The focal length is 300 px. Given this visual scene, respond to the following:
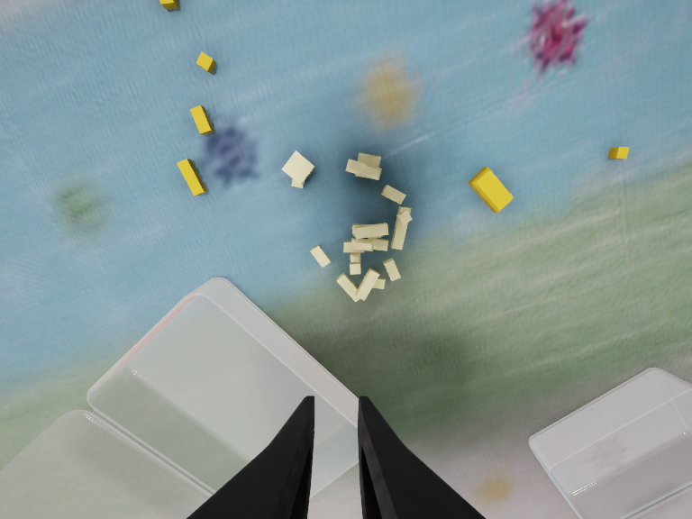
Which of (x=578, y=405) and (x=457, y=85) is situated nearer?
(x=457, y=85)

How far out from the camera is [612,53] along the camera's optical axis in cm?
10.5

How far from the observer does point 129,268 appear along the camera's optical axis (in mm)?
117

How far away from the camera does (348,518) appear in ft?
0.518

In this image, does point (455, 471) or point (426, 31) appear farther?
point (455, 471)

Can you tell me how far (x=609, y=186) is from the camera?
11.7 cm

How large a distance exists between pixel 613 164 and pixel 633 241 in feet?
0.113

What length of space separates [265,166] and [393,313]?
0.078 meters

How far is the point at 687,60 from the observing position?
0.106 m

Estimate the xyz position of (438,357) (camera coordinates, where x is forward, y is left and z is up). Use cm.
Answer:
(13.4, -4.2, -4.4)

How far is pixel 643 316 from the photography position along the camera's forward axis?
0.436 ft

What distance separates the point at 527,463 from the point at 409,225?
0.141 m

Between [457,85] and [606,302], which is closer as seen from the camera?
[457,85]

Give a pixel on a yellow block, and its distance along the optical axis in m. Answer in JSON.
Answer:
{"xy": [485, 189], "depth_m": 0.111}

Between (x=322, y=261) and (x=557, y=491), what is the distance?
0.179 m

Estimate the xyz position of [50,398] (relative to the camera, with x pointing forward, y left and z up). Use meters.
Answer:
(0.131, 0.130, -0.062)

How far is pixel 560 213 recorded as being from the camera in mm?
119

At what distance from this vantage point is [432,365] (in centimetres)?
13.5

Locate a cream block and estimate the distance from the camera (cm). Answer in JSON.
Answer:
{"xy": [363, 230], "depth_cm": 10.9}
